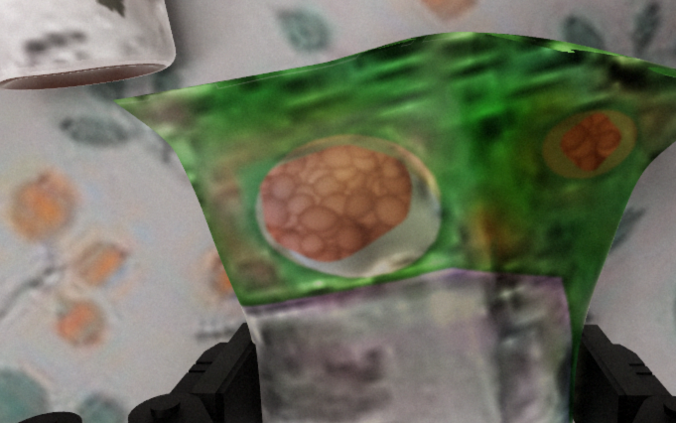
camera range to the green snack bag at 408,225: 4.6 inches.
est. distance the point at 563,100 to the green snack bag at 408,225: 1.6 inches.
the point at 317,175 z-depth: 4.7 inches.
